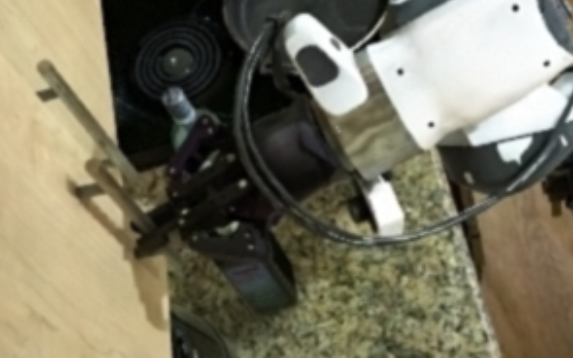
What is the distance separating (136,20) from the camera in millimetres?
1740

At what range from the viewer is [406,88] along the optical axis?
0.73m

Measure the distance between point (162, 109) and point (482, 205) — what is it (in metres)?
0.94

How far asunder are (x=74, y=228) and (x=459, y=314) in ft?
2.81

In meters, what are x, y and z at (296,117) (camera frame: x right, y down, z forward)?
(0.007, -0.045, 0.758)

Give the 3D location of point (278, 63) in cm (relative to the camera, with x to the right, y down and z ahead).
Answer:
(-0.6, -9.2, 81.9)

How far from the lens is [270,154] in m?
0.76

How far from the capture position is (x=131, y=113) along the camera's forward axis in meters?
1.66

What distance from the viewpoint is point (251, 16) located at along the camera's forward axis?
5.497 ft

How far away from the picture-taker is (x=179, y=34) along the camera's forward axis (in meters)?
1.70

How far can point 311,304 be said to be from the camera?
4.994ft

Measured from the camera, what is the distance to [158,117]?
1649 millimetres

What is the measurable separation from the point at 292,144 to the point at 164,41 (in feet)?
3.36

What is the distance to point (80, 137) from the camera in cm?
89.0

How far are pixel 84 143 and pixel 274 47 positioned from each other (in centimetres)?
20.0

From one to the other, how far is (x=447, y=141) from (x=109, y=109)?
13.75 inches

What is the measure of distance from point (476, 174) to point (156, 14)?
101.7 centimetres

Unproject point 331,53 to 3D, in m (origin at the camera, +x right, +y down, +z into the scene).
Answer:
(0.031, -0.088, 0.727)
